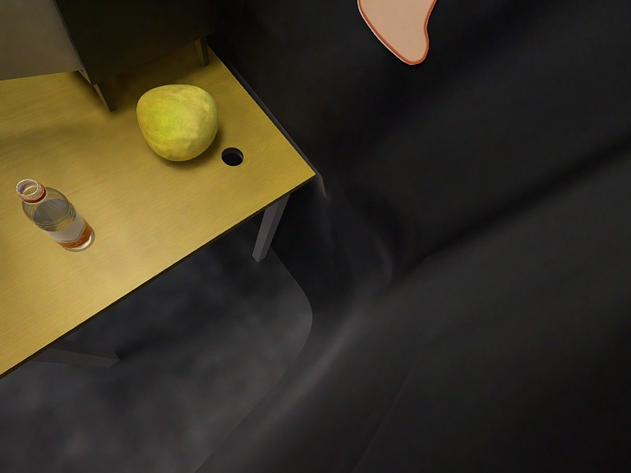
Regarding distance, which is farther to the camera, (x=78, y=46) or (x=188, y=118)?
(x=188, y=118)

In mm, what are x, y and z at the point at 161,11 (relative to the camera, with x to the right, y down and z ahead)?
(-305, -445, 712)

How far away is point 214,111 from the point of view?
2.647 ft

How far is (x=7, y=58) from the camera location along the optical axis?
636 mm

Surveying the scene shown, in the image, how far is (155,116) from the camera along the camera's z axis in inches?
29.71

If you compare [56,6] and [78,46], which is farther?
[78,46]

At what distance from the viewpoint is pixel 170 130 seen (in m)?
0.753

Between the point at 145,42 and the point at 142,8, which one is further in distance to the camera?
the point at 145,42

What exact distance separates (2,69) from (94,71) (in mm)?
144

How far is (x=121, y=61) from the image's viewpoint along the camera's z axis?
0.733 metres

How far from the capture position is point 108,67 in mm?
724

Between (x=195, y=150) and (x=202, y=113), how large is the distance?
8.1 cm

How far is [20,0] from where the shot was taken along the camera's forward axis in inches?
22.23

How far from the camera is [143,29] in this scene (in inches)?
28.06

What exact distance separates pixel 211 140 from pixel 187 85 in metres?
0.127

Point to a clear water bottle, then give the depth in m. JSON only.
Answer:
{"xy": [64, 227], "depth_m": 0.613}

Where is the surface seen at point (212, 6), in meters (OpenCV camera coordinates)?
(-0.227, -0.506, 0.793)

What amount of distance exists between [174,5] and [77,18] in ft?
0.626
